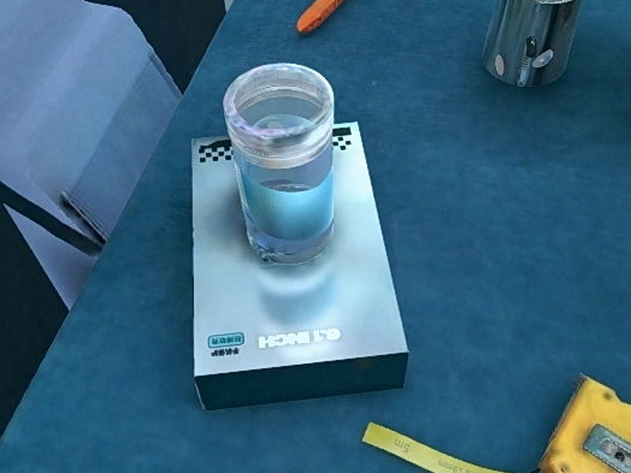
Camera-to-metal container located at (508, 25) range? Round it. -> 54cm
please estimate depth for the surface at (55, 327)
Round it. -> 70cm
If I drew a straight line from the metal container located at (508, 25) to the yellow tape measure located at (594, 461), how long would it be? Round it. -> 34cm
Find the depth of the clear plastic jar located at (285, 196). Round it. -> 36cm
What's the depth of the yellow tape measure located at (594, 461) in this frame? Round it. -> 36cm
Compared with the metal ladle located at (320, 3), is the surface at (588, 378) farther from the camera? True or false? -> false
